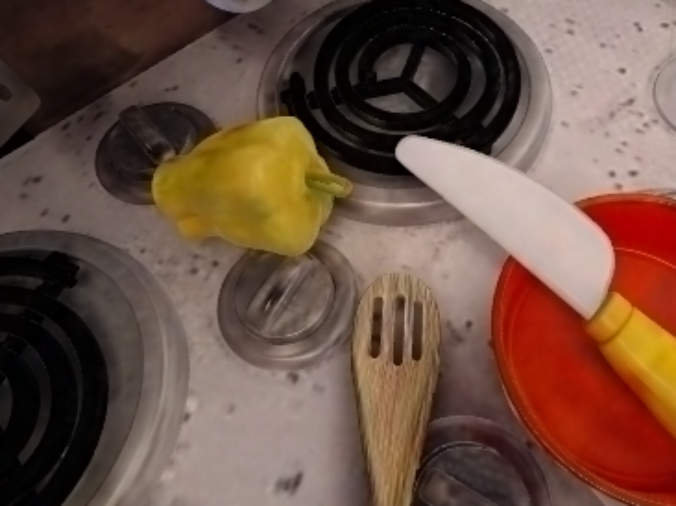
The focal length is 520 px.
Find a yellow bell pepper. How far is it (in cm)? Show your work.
Location: (242, 163)
Opposite edges: (207, 136), (300, 254)
Size in pixels = √((300 - 207)² + (254 - 136)²) = 150 px
Physical size ≈ 5.2 cm
Depth = focal length · physical size / size in pixels = 520 · 5.2 / 150 = 18.0 cm
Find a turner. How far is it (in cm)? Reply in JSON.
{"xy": [6, 119], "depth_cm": 16.4}
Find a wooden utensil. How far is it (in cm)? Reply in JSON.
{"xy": [385, 403], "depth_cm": 17.2}
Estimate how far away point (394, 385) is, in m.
0.175
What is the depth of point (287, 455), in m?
0.176
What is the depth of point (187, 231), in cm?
20.0
